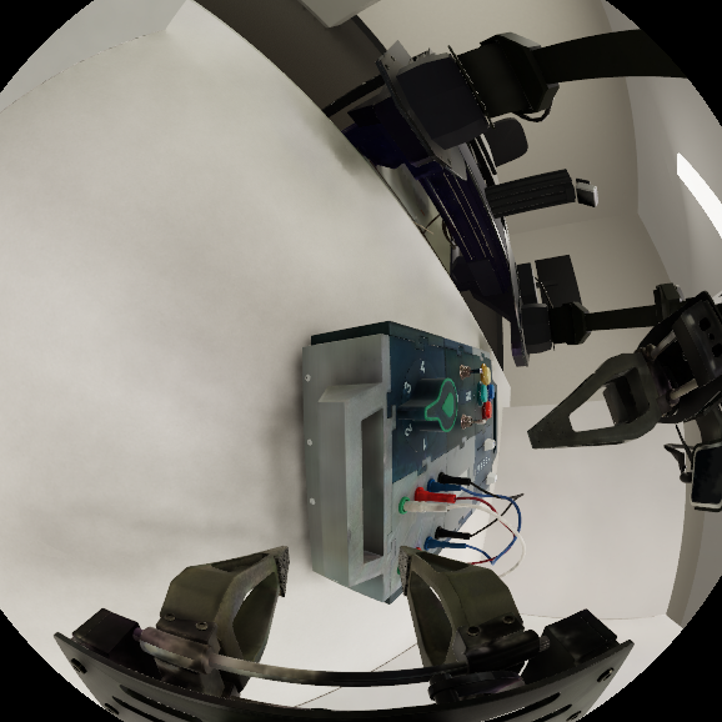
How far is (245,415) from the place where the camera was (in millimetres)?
194

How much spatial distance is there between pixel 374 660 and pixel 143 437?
447mm

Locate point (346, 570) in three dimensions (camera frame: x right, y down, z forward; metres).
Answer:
(-0.007, 0.125, 0.148)

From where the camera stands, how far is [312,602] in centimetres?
21.9

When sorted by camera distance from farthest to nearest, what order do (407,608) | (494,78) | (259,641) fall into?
(407,608), (494,78), (259,641)

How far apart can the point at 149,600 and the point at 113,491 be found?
3.14 inches

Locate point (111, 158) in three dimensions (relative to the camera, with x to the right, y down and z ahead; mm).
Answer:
(-158, -129, 111)

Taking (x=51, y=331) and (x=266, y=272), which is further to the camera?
(x=266, y=272)

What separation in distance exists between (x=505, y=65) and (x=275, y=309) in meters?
0.367

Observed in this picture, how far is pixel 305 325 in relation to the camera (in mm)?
246

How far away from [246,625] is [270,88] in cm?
42.8

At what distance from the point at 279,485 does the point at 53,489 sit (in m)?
0.160

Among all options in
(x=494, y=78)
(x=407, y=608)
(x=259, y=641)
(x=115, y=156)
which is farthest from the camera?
(x=407, y=608)

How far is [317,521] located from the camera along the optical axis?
21.6cm

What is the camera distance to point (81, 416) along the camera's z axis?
0.351 feet

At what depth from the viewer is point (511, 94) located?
0.697 feet

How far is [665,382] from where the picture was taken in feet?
0.360

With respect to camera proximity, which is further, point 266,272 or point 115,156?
point 266,272

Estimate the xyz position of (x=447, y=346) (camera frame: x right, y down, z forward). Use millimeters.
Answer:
(85, -14, 285)

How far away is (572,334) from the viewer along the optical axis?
0.598m

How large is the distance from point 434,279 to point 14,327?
1.718ft

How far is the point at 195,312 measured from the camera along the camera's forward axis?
6.64 inches

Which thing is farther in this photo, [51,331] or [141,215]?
[141,215]
